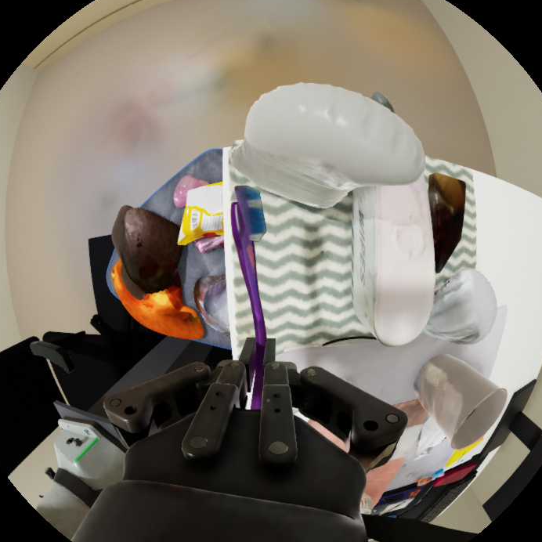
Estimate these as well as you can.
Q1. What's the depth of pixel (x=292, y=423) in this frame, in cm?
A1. 6.5 centimetres

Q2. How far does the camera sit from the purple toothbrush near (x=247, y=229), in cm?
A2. 13.6 centimetres

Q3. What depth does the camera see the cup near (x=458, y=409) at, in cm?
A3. 14.7 centimetres

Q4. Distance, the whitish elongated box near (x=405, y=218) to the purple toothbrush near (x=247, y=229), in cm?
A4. 12.9 centimetres

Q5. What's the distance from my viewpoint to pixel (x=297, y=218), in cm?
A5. 22.5 centimetres

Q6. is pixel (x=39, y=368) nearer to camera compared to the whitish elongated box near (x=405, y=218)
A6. no

